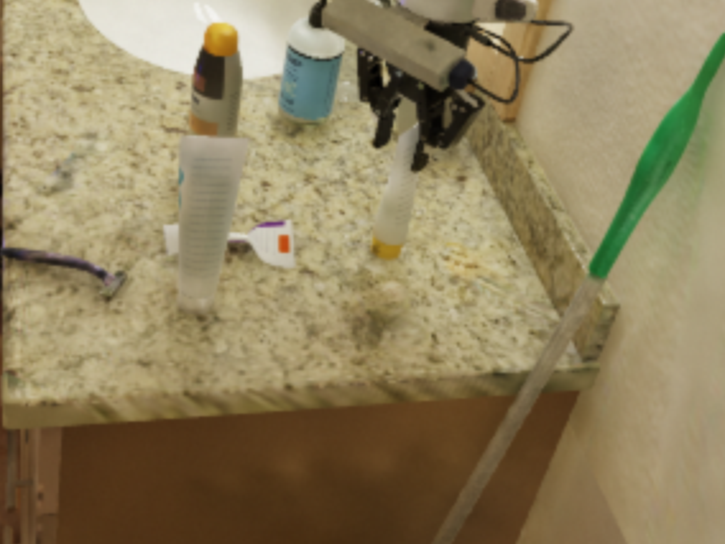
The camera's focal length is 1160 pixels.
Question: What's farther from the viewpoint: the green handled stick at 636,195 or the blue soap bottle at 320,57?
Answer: The blue soap bottle

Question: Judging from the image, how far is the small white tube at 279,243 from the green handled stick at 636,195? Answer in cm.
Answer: 38.5 centimeters

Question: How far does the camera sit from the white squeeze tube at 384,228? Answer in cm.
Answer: 121.3 centimeters

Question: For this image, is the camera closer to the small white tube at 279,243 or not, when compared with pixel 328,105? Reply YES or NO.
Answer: YES

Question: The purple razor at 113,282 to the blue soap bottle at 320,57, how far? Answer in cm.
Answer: 38.1 centimeters

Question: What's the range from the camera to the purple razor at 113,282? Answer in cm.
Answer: 113.0 centimeters

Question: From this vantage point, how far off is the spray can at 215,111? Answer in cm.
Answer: 121.1 centimeters

